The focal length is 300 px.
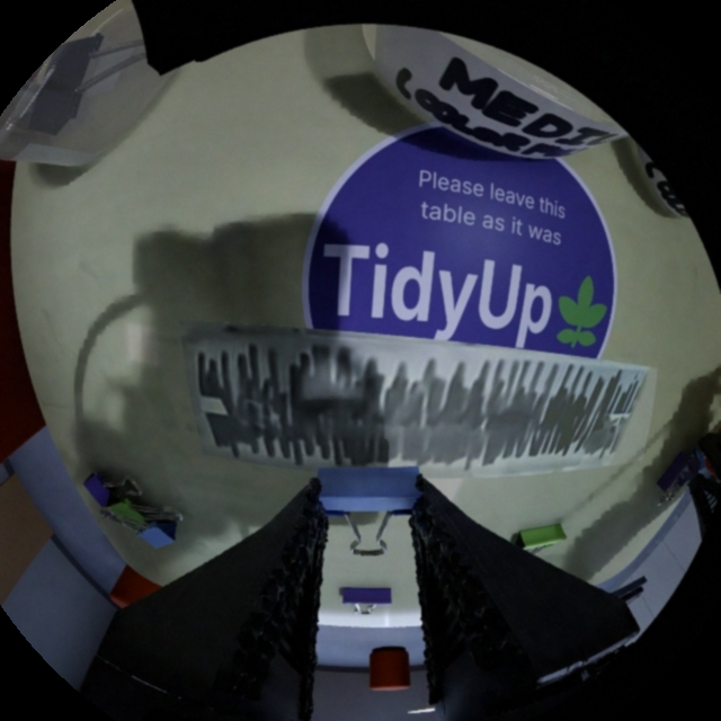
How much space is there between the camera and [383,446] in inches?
4.61

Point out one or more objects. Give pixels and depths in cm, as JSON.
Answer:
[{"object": "green clip", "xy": [127, 508], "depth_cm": 12.6}, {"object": "purple binder clip", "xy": [669, 477], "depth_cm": 12.6}, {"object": "blue clip", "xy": [344, 495], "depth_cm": 8.1}]

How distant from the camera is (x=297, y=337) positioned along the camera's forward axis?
0.333 ft

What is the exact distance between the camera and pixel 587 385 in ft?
0.350

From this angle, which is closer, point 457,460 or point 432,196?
point 432,196

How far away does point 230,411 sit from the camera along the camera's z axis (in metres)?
0.113

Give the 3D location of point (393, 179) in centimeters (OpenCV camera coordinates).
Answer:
(1.0, -5.7, 8.3)

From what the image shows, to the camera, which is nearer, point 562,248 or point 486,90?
point 486,90

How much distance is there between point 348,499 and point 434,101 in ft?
0.389

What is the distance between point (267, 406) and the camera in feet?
0.366

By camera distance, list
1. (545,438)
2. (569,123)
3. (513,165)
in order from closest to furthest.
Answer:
(569,123) < (513,165) < (545,438)

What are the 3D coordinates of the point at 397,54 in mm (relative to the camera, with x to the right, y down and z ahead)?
(10, -81, 49)

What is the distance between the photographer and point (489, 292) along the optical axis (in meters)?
0.095

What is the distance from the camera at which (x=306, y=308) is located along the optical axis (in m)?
0.098

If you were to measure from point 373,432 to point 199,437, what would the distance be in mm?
77

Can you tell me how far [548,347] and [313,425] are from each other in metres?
0.097

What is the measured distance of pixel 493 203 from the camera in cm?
8.4
